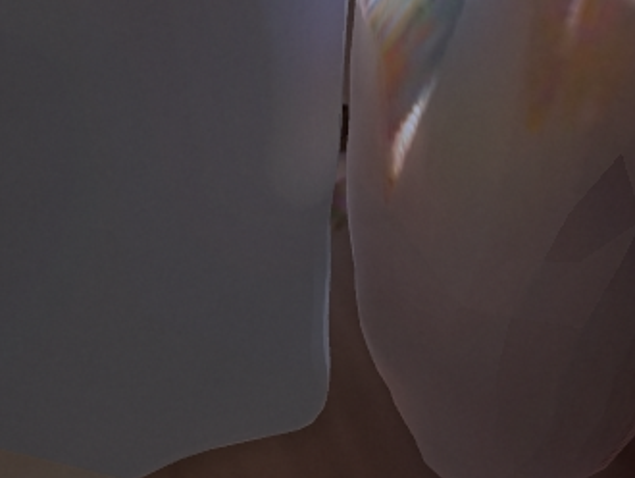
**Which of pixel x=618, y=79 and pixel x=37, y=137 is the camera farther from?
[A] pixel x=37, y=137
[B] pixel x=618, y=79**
A

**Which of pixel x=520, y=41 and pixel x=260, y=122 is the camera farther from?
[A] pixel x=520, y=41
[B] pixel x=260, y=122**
B

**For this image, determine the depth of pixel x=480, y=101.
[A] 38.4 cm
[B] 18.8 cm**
B

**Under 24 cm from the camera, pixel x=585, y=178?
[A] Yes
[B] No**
A

